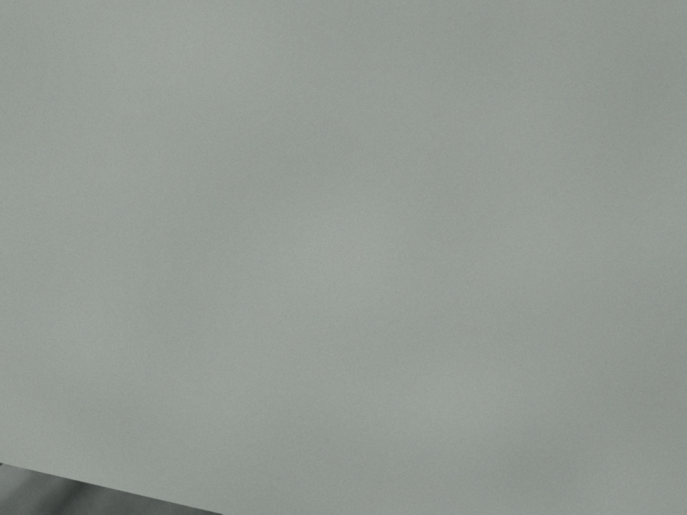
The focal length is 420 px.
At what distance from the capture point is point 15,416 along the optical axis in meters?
0.67

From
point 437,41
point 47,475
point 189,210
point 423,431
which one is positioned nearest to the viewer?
point 437,41

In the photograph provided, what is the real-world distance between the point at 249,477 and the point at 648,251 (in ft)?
2.27

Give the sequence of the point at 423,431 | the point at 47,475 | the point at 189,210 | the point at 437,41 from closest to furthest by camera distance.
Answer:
the point at 437,41 → the point at 189,210 → the point at 423,431 → the point at 47,475

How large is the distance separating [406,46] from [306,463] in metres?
0.64

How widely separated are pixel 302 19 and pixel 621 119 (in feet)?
1.45

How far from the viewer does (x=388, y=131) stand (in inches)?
22.29

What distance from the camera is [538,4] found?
53.0cm

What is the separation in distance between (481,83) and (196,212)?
1.412 ft

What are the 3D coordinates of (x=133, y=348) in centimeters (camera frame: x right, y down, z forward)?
(-32.4, 14.0, 64.0)

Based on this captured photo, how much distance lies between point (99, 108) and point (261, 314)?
365 millimetres

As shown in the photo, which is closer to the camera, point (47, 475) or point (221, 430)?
point (221, 430)

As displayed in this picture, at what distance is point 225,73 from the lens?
1.839ft

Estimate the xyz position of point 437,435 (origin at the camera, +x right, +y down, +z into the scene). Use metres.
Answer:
(0.147, 0.278, 0.647)

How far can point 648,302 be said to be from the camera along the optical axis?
59.5 cm

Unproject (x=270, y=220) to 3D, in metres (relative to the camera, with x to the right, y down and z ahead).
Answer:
(-0.104, -0.052, 0.595)

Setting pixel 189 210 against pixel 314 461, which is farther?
pixel 314 461

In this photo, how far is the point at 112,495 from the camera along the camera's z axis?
1190mm

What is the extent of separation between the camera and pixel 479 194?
0.58m

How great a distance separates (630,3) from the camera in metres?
0.53

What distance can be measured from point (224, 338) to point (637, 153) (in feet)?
2.09

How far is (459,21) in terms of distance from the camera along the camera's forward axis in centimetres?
53.7

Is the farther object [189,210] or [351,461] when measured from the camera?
[351,461]
